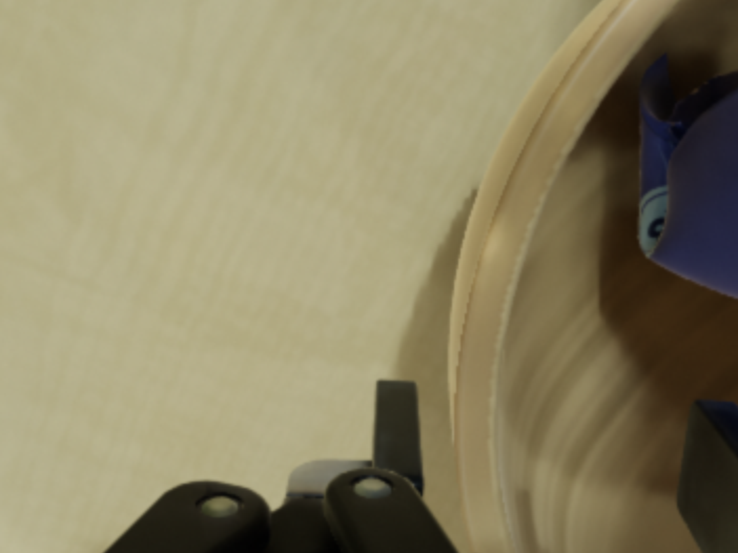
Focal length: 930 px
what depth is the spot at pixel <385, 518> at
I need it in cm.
About 11.1 centimetres
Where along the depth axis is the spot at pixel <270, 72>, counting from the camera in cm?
About 30.8 centimetres
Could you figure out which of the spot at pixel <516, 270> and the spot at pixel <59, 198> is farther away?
The spot at pixel <59, 198>
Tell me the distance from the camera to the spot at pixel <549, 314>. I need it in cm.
About 32.3 centimetres
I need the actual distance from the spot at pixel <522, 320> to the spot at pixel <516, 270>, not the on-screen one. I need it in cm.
About 11.0 centimetres
